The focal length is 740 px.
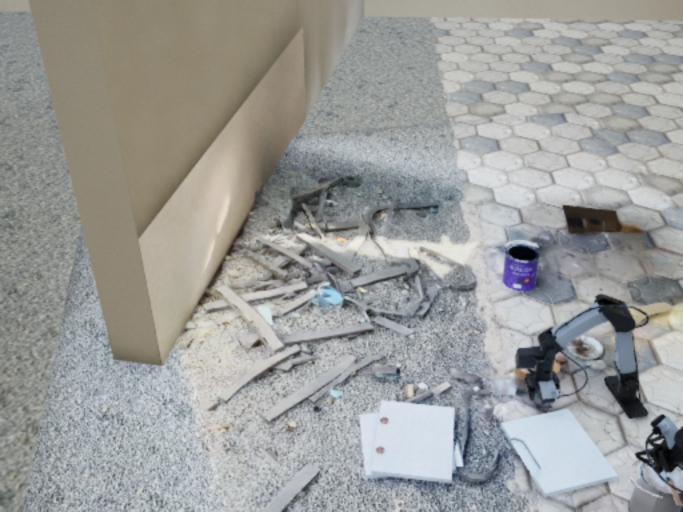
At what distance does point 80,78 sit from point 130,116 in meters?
0.201

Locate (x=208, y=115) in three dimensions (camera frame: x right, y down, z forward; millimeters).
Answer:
(-542, -575, 3020)

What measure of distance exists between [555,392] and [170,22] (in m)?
1.834

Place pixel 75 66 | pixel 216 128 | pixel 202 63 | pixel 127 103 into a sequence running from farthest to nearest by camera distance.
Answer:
pixel 216 128 → pixel 202 63 → pixel 127 103 → pixel 75 66

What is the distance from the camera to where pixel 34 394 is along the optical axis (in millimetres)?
2722

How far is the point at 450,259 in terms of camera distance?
3350 millimetres

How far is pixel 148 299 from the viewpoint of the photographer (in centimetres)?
262.3

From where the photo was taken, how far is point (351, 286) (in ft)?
10.496

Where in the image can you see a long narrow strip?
(431, 395)

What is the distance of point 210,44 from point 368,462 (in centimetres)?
172.6

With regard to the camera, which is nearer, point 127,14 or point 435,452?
point 127,14

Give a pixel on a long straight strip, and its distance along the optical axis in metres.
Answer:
(310, 239), 3.471 metres

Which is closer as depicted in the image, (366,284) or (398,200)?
(366,284)

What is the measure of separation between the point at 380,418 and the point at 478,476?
1.253ft

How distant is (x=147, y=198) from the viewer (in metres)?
2.520

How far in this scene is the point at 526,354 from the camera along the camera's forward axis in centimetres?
250.7

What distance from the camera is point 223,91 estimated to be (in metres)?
3.165

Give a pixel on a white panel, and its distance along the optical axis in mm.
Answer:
[571,464], 2372 mm

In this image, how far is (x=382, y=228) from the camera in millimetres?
3559

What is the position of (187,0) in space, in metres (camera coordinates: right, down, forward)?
(-0.560, -0.928, 2.685)
